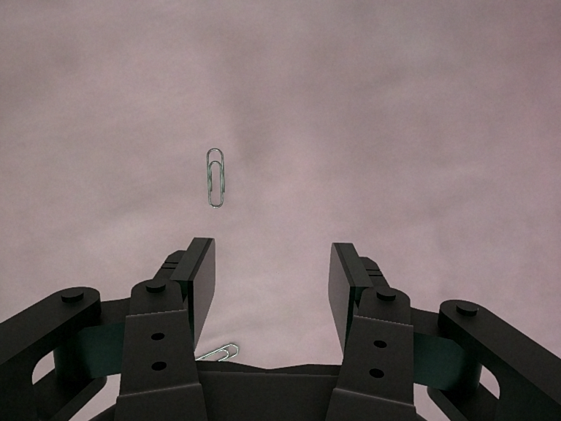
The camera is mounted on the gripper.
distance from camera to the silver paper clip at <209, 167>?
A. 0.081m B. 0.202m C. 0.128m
B
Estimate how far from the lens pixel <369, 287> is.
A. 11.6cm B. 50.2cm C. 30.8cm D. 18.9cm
A
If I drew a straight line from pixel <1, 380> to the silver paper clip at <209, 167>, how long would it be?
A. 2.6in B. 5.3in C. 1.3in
B
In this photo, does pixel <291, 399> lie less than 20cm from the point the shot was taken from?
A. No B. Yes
B
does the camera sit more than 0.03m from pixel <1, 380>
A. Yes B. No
A
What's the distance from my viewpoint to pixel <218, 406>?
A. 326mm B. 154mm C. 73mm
C
